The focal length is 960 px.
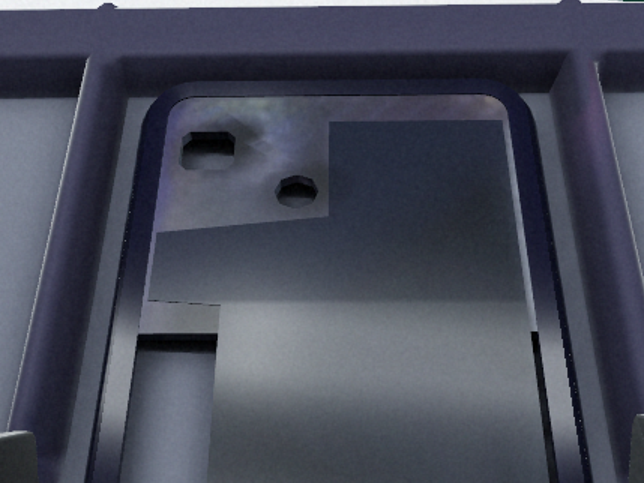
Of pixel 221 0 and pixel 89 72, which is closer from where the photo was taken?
pixel 89 72

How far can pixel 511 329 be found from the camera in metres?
0.148

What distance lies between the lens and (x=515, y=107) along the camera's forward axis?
173 mm

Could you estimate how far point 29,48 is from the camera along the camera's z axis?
0.595 feet

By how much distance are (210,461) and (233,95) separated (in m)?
0.070

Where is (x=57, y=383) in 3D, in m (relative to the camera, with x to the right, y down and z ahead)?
(-0.040, 0.021, 0.147)

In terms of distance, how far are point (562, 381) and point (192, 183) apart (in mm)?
69

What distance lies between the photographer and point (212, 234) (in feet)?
0.524

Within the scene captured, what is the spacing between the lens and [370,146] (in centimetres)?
16.9

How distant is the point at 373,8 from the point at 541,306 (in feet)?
0.229

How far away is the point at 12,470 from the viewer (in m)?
0.116

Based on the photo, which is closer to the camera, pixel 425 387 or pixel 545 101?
pixel 425 387

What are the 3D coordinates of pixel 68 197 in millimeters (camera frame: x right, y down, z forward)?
(-42, -7, 161)

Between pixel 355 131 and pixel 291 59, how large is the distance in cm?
2.1

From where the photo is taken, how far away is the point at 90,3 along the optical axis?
0.211 m

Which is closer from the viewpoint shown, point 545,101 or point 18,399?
point 18,399

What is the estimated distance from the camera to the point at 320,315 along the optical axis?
15.1cm

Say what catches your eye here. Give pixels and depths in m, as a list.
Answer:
- black housing [350,350]: 0.147 m
